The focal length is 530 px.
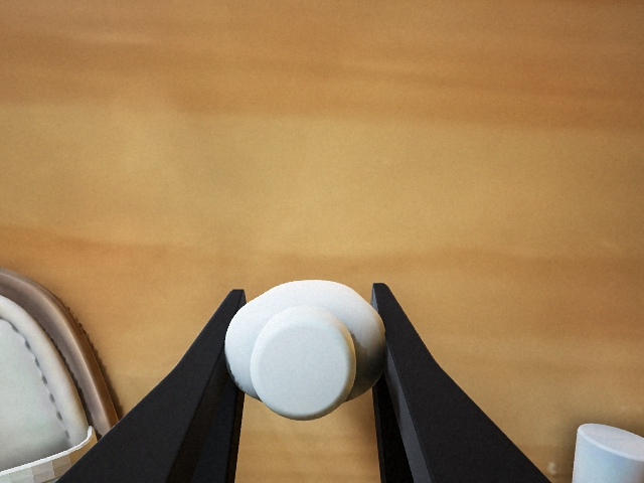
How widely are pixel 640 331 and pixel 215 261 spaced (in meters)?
0.14

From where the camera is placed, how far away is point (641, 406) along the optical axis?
0.17m

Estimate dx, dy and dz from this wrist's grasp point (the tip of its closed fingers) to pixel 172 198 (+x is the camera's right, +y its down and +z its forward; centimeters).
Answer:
(-4.5, -2.9, 4.2)

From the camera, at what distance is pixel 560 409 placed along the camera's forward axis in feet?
0.56

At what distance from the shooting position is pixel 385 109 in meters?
0.17

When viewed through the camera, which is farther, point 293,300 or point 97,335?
point 97,335

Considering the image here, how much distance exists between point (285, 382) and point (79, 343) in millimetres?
110

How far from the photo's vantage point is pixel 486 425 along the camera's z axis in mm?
78

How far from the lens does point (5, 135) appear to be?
0.569ft

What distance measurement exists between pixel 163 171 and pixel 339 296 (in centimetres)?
9.6

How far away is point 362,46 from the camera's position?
0.17 metres

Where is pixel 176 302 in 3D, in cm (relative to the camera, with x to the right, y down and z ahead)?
(-4.7, 2.0, 17.1)

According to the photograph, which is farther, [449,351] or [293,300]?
[449,351]

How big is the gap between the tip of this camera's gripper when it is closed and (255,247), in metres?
0.05

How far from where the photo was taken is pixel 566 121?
0.564 ft

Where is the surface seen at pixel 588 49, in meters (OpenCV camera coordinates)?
(0.087, -0.063, 0.173)

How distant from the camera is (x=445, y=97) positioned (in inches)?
6.79

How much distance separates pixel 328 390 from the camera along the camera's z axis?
8.4 centimetres

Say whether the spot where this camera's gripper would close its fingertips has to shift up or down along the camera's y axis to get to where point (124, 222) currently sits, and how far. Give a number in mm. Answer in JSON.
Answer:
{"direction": "up", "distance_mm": 21}

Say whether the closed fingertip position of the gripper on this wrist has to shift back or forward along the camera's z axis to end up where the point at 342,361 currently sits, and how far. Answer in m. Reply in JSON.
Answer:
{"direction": "back", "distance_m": 0.047}

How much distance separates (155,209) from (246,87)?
5.0 centimetres

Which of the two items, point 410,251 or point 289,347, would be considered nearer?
point 289,347

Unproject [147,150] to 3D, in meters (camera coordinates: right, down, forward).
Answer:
(-0.057, -0.030, 0.173)

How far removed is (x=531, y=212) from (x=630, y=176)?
34 mm

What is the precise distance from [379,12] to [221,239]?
0.298 feet
